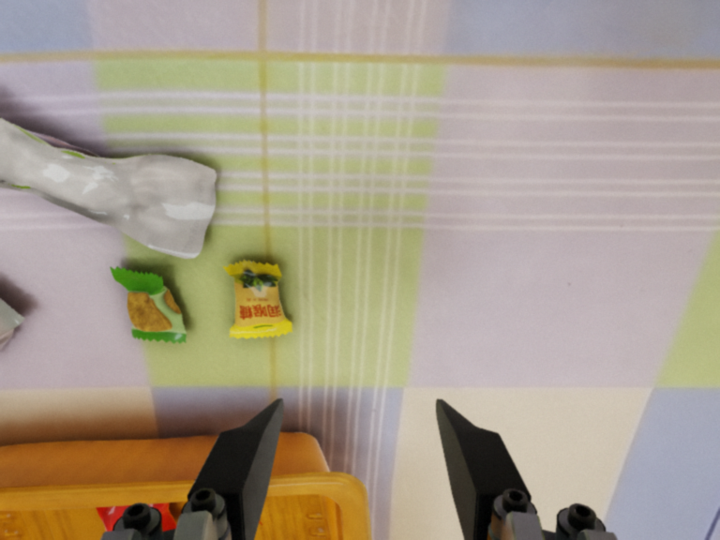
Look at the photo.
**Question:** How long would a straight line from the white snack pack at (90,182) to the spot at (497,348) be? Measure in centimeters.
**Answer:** around 20.8 cm

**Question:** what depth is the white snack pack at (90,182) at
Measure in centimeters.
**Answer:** around 18.7 cm

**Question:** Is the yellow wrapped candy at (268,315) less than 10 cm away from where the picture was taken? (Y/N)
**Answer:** N

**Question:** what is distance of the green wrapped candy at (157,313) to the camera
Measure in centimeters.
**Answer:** around 21.7 cm

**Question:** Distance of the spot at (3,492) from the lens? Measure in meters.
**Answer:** around 0.205 m

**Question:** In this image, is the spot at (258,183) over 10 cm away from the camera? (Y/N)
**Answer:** Y

